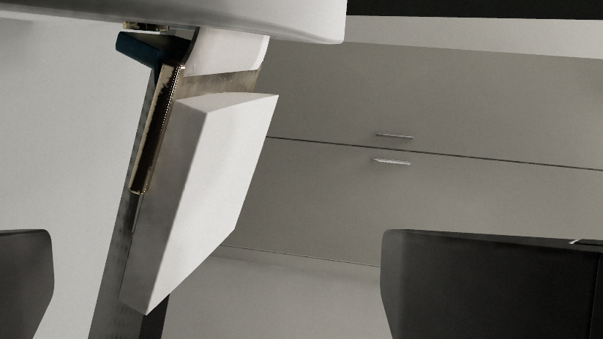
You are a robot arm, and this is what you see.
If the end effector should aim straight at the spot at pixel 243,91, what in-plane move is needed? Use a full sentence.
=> In its own frame, the gripper should go toward the spot at pixel 243,91 by 0.3 cm to the right and 2.1 cm up.
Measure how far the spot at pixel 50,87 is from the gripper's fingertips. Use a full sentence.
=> The distance from the fingertips to the spot at pixel 50,87 is 18.4 cm.
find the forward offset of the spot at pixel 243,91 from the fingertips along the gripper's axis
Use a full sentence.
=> The approach-axis offset between the TCP and the spot at pixel 243,91 is 2.6 cm.
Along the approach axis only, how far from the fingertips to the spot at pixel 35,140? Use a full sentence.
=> For the fingertips to be even with the spot at pixel 35,140, the arm must advance 15.4 cm.
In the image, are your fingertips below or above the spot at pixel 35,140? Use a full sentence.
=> The fingertips appear below the spot at pixel 35,140 in the image.
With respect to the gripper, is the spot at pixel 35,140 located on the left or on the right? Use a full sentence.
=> Relative to my fingers, the spot at pixel 35,140 is on my left.
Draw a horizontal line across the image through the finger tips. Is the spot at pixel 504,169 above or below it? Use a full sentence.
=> The spot at pixel 504,169 appears above the finger tips in the image.
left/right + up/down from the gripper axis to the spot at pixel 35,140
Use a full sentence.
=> To center the spot at pixel 35,140 on the tool axis, the gripper moves 8.3 cm to the left and 2.0 cm down.
